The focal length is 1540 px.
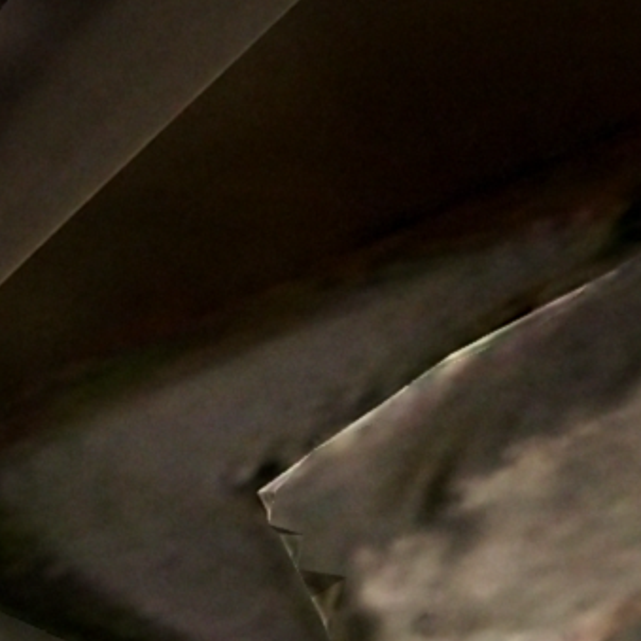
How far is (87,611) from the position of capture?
12.7cm

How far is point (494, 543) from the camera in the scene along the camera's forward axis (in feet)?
0.39

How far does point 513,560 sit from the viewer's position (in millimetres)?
118

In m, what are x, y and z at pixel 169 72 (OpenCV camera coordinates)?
(-0.003, -0.004, 0.029)

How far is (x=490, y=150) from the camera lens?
0.458 ft

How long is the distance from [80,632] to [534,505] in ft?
0.13

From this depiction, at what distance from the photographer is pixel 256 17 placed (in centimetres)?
2.9

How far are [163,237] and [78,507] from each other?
0.083 feet

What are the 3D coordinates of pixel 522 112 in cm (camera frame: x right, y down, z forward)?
(1.8, -1.9, 14.1)

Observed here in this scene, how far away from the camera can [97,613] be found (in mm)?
127

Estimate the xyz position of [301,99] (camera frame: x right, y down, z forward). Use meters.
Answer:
(-0.002, -0.020, 0.142)

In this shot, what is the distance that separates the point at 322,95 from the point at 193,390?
0.03 m

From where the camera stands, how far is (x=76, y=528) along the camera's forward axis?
0.423 ft

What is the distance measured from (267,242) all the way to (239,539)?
0.03m

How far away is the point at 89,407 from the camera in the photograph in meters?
0.13

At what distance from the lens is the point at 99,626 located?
0.13 m
